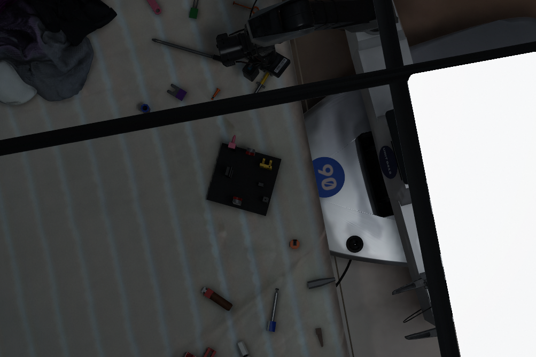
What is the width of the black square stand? 0.14 meters wide.
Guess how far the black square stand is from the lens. It's roughly 4.40 meters from the lens.
